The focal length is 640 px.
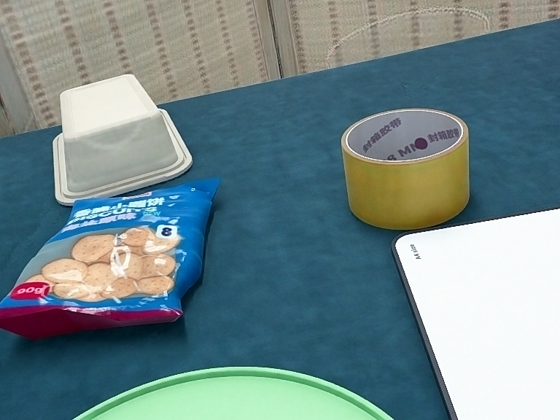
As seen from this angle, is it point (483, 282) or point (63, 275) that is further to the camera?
point (63, 275)

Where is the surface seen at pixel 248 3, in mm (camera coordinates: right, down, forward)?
(-49, -319, 993)

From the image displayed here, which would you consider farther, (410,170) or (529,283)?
(410,170)

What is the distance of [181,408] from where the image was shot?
17.4cm

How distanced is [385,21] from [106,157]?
22.69 inches

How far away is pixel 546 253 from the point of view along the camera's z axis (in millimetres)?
381

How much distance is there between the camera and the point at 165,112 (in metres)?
0.681

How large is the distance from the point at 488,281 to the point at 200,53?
66.9 centimetres

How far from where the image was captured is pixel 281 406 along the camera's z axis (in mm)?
169

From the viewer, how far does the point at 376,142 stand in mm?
485

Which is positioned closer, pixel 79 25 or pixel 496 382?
pixel 496 382

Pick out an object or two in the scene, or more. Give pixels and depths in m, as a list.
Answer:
- blue snack bag [94, 249]: 0.422 m
- yellow tape roll [383, 179]: 0.418 m

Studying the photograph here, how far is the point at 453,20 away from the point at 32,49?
575mm

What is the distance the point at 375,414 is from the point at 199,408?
4.7 centimetres

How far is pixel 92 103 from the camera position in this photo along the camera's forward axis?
59.6 centimetres

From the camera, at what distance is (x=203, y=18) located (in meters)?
0.928

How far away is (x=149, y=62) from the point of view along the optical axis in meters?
0.869

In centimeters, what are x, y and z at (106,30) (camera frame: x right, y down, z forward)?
(-21.8, -22.5, 81.1)
